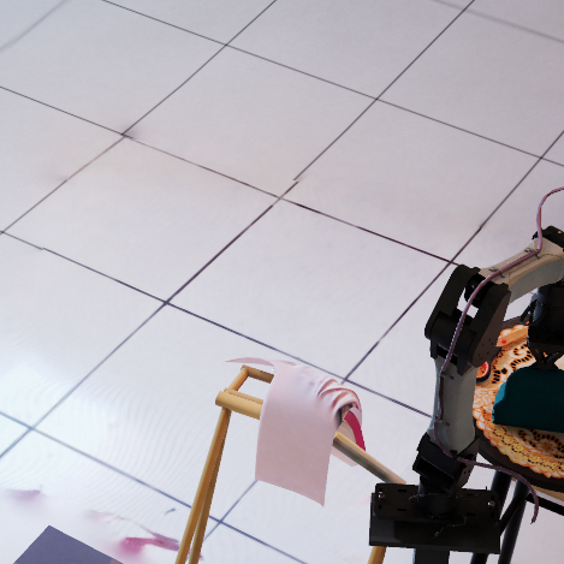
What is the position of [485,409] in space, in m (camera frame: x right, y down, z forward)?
(0.349, 0.219, 3.358)

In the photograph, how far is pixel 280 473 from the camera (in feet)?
11.155

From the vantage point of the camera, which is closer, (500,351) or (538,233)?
(538,233)

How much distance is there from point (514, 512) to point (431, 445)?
0.738m

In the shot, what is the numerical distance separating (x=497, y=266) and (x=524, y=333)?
0.590 m

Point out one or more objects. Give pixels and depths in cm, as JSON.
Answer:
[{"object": "pink garment", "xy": [291, 437], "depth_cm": 333.5}, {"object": "teal fabric", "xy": [517, 398], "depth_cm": 326.0}]

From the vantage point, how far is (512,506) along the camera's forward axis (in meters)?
3.739

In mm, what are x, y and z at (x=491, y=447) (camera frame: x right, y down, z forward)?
(352, 280, 3295)

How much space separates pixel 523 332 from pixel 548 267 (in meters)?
0.532

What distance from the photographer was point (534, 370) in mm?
3231

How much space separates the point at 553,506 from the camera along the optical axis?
3.743 metres

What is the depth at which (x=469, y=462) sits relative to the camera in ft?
9.967

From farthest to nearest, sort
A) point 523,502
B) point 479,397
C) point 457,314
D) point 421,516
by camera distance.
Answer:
point 523,502, point 479,397, point 421,516, point 457,314

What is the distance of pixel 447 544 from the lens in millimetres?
3122

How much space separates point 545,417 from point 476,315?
490mm

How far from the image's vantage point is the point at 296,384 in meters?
3.325

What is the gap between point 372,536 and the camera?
3.130m

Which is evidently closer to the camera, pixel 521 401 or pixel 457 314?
pixel 457 314
